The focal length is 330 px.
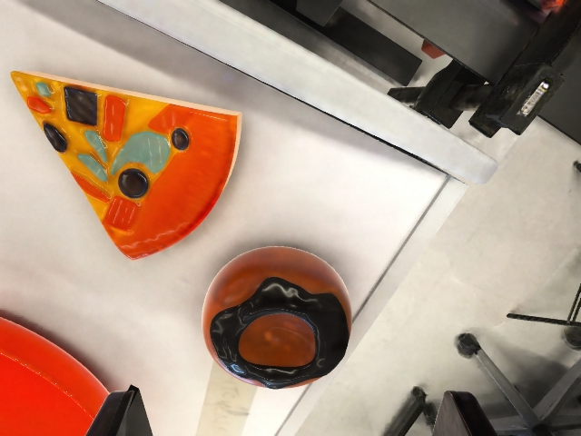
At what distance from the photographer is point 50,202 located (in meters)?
0.128

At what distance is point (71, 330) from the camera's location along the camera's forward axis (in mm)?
152

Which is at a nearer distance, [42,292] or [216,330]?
[216,330]

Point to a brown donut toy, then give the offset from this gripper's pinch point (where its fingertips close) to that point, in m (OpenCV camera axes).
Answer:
[296,292], offset (0.002, -0.022, 0.020)

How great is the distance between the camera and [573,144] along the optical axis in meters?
0.945

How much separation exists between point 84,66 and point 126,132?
2.9 cm

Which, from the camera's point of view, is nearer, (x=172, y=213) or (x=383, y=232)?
(x=172, y=213)

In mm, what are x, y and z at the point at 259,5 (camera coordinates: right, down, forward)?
(-76, -512, 805)

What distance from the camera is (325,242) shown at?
0.136 m

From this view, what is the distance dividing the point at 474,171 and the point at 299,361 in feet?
0.302

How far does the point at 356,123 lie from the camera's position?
7.8 centimetres

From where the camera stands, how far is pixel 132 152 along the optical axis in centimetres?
10.5

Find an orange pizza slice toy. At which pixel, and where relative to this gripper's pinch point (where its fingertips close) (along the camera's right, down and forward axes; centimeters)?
(162, 158), offset (-4.0, -6.7, 0.9)

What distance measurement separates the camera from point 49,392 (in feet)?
0.536

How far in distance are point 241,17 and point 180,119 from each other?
0.047 m

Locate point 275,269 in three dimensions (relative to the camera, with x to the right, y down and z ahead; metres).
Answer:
(-0.005, 0.018, 0.118)

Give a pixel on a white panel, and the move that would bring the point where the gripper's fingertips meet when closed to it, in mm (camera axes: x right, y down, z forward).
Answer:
(314, 81), offset (5, -77, -27)

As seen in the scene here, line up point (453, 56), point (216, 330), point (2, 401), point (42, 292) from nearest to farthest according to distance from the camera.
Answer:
1. point (216, 330)
2. point (42, 292)
3. point (2, 401)
4. point (453, 56)

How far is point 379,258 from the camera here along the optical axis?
0.140 meters

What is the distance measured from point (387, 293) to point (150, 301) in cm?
10.4
